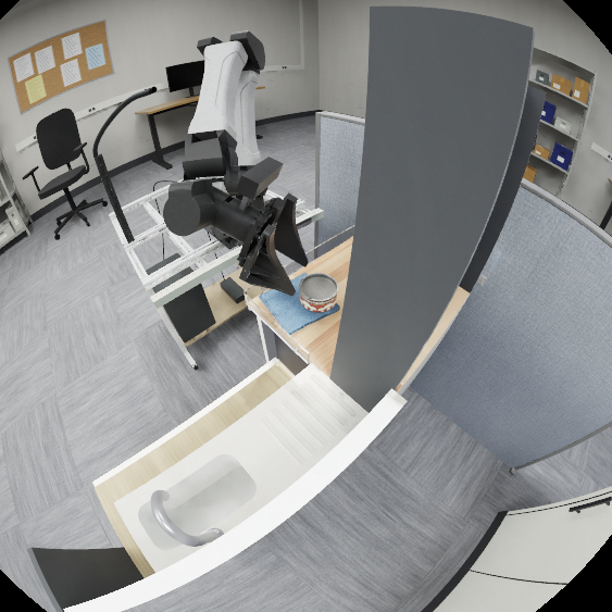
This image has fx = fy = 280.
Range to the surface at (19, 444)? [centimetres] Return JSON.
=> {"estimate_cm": 67.2}
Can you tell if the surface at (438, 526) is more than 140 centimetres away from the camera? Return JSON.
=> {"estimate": false}
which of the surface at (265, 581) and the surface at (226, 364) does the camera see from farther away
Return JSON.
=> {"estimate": "surface at (226, 364)"}
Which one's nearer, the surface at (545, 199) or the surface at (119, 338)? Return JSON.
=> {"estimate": "surface at (545, 199)"}
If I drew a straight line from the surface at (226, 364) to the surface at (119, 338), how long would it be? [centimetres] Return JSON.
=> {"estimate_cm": 59.4}
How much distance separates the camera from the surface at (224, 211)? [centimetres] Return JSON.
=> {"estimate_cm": 36.8}
